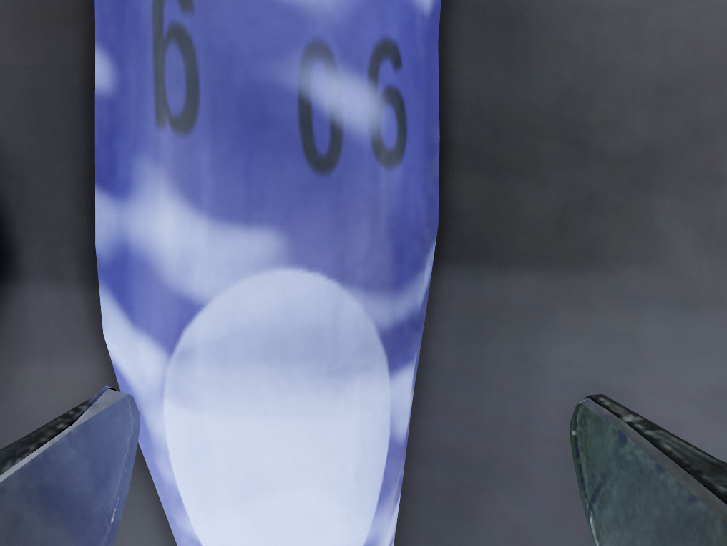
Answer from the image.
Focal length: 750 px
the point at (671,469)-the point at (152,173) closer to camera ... point at (671,469)
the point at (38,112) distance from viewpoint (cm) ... 16.0
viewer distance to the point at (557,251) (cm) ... 17.9
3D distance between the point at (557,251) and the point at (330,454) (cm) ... 7.1
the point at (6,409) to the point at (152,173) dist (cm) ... 8.6
